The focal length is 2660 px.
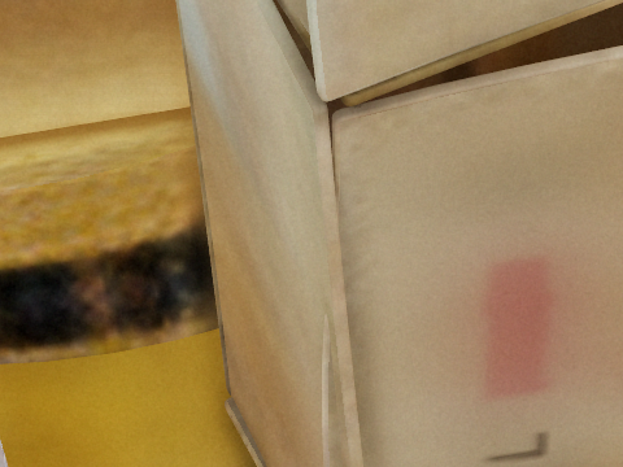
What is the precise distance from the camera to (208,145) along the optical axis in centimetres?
86.0

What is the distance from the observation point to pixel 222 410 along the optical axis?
987mm

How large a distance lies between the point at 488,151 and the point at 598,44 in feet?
0.785

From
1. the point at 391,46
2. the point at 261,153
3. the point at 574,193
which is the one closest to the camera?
the point at 391,46

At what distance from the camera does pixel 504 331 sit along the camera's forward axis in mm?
768

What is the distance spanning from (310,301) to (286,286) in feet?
0.115

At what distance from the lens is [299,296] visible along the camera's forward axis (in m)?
0.786

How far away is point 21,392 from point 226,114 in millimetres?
229

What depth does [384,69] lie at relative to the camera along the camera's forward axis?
0.671 metres

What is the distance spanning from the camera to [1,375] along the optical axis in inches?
39.47

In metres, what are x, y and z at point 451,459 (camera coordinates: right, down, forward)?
(0.043, 0.070, 0.817)

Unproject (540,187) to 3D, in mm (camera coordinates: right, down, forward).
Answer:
(62, -12, 717)

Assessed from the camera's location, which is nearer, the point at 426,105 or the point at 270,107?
the point at 426,105

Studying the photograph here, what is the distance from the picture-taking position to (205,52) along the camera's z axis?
2.645 feet

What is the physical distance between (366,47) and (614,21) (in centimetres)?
28.0

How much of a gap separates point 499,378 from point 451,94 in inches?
5.29

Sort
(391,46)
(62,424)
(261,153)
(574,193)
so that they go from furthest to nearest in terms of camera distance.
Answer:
(62,424) → (261,153) → (574,193) → (391,46)

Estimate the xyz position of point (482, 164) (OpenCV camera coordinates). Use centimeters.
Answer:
(4.5, -1.8, 70.6)

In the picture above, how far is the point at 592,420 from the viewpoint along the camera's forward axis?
0.809 metres

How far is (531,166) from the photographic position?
0.709 meters

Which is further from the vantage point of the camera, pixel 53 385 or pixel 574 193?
pixel 53 385

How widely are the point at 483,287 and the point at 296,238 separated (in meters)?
0.055

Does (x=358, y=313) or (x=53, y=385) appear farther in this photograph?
(x=53, y=385)
